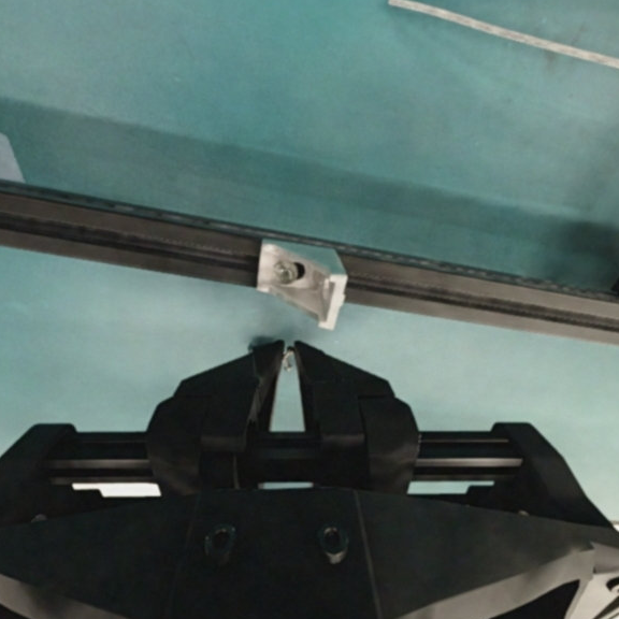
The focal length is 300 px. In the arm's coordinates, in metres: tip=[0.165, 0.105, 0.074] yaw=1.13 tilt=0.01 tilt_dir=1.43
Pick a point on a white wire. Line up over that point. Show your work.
White wire: at (399, 1)
Spot straight below the gripper: (289, 337)
Gap right in the picture ~ 0.037 m
Gap up in the picture ~ 0.141 m
Picture right, in the arm's axes = (cos(yaw), sin(yaw)) = (cos(1.13), sin(1.13)) = (0.427, 0.904)
Picture up, in the arm's axes = (-sin(yaw), cos(yaw)) = (-0.904, 0.427)
Move = gap right * picture right + gap up * picture up = 0.037 * (0.427, 0.904) + 0.141 * (-0.904, 0.427) = (-0.112, 0.094) m
New position = tip + move = (0.165, 0.105) + (-0.112, 0.094) = (0.053, 0.199) m
Distance to move = sqrt((-0.112)**2 + 0.094**2) = 0.146 m
Lined up to begin with (within 0.02 m)? 0.146 >= 0.02, so no
